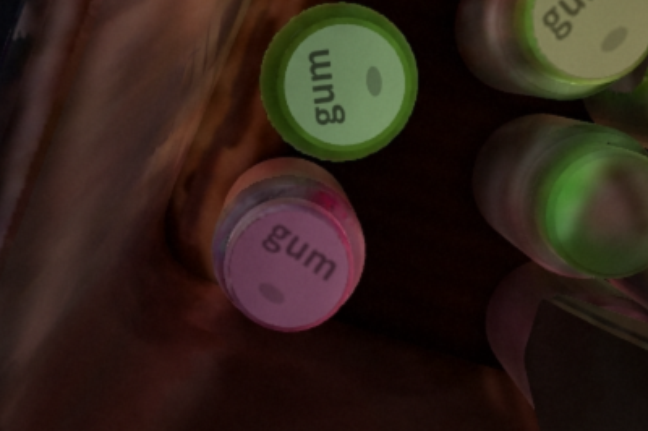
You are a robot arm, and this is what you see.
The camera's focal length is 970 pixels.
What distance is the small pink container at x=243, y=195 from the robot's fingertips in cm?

18.6

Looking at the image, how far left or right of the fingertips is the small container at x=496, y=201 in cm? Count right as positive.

+8.2

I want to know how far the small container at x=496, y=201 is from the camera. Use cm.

31.7

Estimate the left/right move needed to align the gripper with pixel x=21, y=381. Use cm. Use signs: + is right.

-5.4

